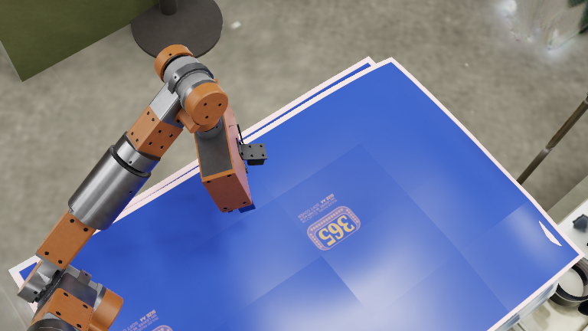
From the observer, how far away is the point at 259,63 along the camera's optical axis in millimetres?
2488

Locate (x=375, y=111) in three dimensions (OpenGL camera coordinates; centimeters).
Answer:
(14.1, 9.3, -116.8)

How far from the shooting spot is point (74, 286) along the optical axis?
802 millimetres

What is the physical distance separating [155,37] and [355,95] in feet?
4.810

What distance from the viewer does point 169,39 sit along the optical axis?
246.7 centimetres

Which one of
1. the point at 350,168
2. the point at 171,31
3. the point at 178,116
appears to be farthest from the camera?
the point at 171,31

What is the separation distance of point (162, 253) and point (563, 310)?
74.1 cm

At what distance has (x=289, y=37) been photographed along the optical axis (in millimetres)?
2547

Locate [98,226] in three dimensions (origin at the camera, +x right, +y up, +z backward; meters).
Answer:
(-0.226, -0.070, -0.783)

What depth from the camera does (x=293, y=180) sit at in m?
1.100

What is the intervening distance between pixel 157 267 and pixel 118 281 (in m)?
0.059

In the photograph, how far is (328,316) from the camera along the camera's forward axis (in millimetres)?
979

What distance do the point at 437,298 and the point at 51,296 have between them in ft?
1.787

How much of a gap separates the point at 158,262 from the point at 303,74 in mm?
1561

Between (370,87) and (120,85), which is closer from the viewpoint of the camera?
(370,87)

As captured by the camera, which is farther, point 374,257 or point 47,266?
point 374,257

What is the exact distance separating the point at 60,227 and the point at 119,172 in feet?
0.335

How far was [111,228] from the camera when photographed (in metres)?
1.042

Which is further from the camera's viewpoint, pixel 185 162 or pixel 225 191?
pixel 185 162

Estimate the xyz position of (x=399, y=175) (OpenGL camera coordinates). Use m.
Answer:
(0.172, -0.017, -1.105)

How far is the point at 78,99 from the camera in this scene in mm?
2365

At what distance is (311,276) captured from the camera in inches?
39.86

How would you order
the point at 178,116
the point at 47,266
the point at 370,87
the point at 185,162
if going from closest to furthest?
the point at 178,116
the point at 47,266
the point at 370,87
the point at 185,162
